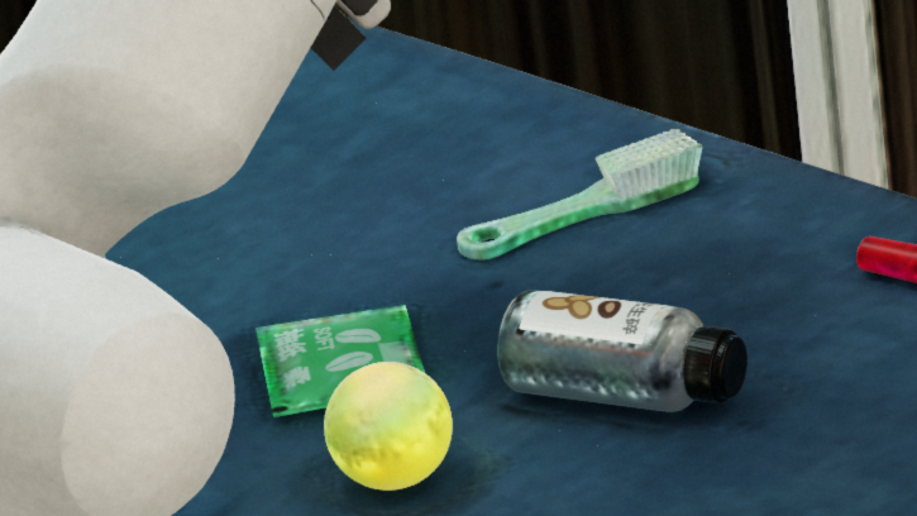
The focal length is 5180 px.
Q: Say the depth of the light green brush @ column 648, row 158. I need it in m.
A: Approx. 2.97 meters
Q: How wide is the yellow ball @ column 412, row 436 from the gripper's point of view? I need it in m.
A: Approx. 0.07 meters
Q: Determine the physical width of the bottle @ column 574, row 359. I need it in m.
A: Approx. 0.06 meters
